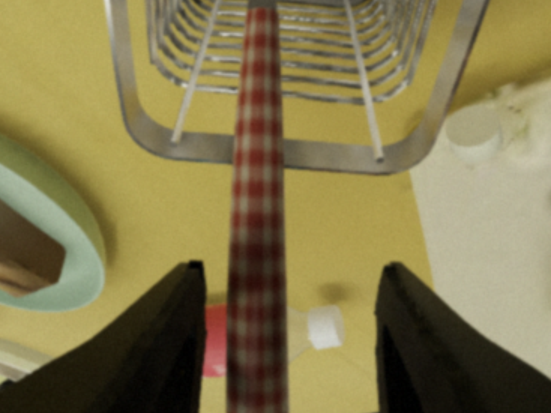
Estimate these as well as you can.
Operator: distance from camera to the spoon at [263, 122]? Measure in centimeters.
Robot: Depth: 9.0 cm.
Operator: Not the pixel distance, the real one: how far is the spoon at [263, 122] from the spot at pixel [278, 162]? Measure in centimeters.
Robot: It comes to 0.9 cm.
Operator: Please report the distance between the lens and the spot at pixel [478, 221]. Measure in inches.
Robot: Roughly 6.2 in from the viewpoint.
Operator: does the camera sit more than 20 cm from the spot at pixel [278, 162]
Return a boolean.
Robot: False
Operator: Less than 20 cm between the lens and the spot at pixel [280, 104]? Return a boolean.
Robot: True
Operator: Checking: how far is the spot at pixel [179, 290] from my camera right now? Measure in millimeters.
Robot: 83 mm or so.
